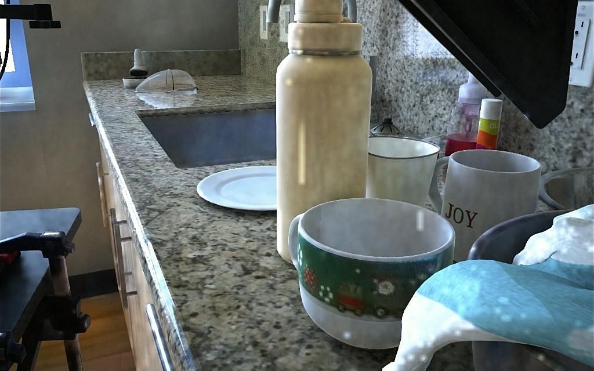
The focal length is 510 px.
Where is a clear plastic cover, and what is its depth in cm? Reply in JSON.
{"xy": [170, 77], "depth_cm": 160.7}
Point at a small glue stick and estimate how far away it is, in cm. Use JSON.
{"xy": [492, 131], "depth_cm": 82.6}
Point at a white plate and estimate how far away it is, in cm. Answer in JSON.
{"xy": [236, 194], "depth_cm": 71.5}
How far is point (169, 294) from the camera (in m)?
0.469
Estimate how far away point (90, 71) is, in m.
1.868
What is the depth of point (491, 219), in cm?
49.2
